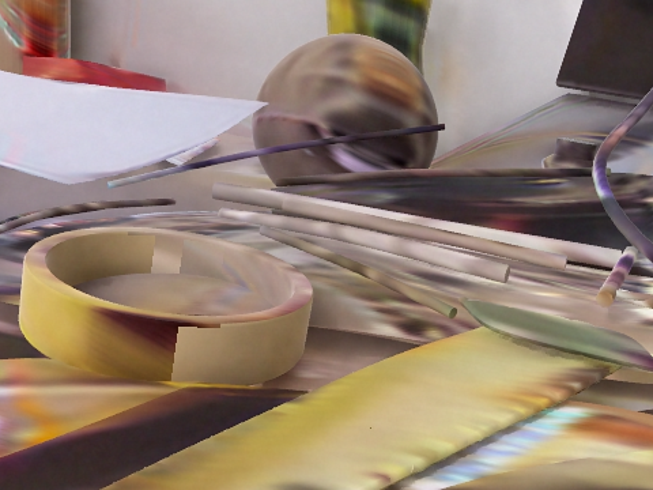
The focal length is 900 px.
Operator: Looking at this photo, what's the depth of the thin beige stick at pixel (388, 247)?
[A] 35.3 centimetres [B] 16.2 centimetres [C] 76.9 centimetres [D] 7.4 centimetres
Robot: A
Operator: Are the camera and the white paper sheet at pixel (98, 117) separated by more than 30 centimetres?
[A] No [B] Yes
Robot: B
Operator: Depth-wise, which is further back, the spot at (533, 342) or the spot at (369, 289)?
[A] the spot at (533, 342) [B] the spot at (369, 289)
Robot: B
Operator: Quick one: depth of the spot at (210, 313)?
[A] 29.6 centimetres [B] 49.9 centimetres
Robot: A
